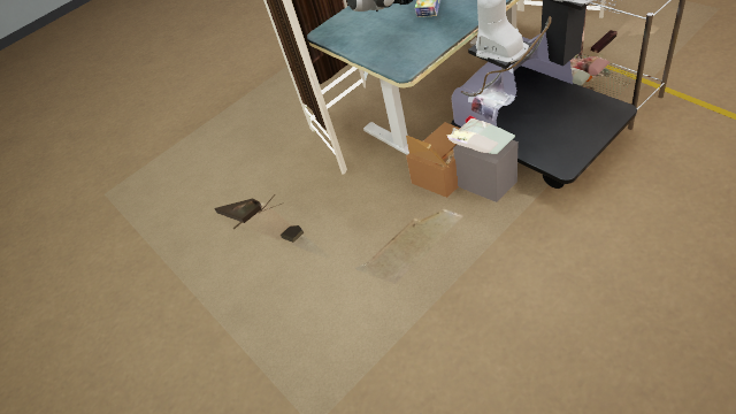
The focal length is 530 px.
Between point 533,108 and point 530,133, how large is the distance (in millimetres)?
193

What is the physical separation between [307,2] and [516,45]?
125.7 cm

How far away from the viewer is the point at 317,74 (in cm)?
316.9

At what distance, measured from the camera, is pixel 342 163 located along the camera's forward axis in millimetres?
2955

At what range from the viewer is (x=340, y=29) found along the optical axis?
2.616 metres

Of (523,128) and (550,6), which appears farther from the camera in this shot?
(523,128)

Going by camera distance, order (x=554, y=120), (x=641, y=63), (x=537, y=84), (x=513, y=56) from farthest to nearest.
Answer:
(x=537, y=84) → (x=554, y=120) → (x=641, y=63) → (x=513, y=56)

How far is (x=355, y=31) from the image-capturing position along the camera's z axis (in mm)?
2575

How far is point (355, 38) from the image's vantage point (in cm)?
253.6

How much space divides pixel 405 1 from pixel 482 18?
0.405 meters

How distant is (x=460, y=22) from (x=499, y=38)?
360 mm

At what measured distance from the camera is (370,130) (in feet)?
10.353

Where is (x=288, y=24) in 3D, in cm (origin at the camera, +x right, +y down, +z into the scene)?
(-37.4, -85.3, 248.4)

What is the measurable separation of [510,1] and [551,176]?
845mm

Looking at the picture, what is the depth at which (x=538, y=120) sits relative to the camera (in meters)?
2.728

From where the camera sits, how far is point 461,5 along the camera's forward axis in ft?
8.332

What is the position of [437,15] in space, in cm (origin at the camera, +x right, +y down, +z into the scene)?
(33.1, -91.0, 252.4)

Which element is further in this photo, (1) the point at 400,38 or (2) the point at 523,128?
(2) the point at 523,128

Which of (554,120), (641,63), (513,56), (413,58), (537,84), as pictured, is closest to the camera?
(513,56)

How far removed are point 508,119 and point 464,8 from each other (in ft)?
2.017

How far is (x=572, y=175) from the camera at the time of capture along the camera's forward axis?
96.68 inches

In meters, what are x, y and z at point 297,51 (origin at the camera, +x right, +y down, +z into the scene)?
(-0.345, -0.760, 2.588)
